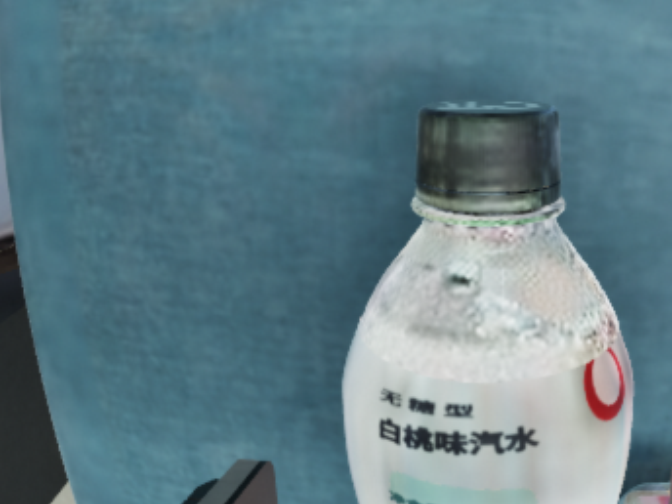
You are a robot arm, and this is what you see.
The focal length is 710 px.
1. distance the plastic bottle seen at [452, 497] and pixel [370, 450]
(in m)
Approximately 0.020 metres
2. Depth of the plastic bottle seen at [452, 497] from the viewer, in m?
Approximately 0.132 metres
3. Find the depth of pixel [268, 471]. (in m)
Approximately 0.145 metres
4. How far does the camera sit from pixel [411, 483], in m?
Approximately 0.136 metres
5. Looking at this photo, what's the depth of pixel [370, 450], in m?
Approximately 0.143 metres
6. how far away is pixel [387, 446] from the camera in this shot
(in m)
Approximately 0.138 metres
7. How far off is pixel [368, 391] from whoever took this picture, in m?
Approximately 0.142 metres
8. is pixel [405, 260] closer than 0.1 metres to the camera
No
